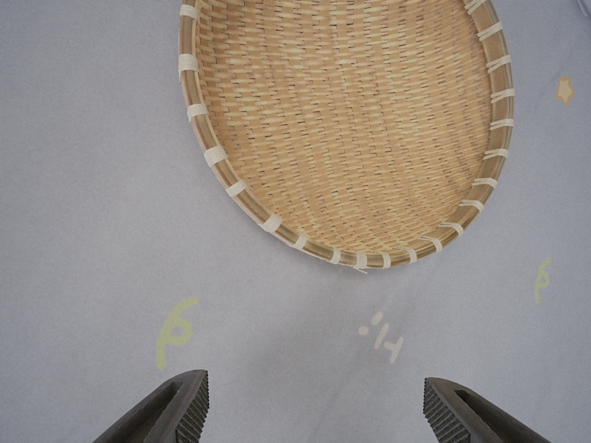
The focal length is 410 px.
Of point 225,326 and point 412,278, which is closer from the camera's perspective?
point 225,326

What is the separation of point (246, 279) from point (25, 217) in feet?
0.518

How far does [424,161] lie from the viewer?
0.391m

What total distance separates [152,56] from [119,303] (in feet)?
0.596

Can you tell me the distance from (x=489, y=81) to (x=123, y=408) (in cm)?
39.8

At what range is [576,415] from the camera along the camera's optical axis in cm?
50.0

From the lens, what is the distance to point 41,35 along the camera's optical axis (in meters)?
0.274

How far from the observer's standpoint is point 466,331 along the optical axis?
42.7cm

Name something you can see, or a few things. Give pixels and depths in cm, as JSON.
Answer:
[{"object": "tan woven basket", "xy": [464, 214], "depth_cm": 33.6}]

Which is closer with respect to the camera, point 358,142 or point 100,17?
point 100,17

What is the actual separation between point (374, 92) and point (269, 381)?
0.273m

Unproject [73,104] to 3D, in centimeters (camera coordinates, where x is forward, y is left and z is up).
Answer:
(28.1, 15.3, 8.0)

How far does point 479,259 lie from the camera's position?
17.25 inches

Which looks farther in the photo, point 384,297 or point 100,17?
point 384,297

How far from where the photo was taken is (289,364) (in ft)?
1.125

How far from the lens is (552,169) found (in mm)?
493

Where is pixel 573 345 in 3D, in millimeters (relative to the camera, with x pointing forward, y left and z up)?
(501, -341, -151)

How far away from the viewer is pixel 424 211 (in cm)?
36.9
